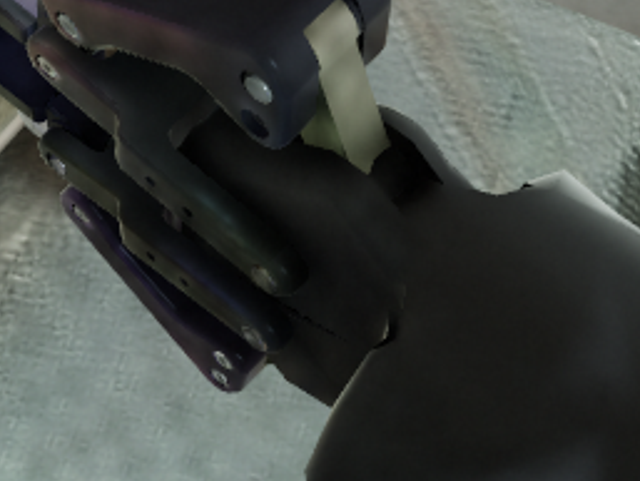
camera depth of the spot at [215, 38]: 22 centimeters
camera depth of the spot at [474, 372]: 23 centimeters
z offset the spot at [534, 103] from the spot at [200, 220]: 55 centimeters
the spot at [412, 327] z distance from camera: 23 centimeters
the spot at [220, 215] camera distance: 25 centimeters
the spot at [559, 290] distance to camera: 23 centimeters
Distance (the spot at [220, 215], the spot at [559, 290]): 6 centimeters
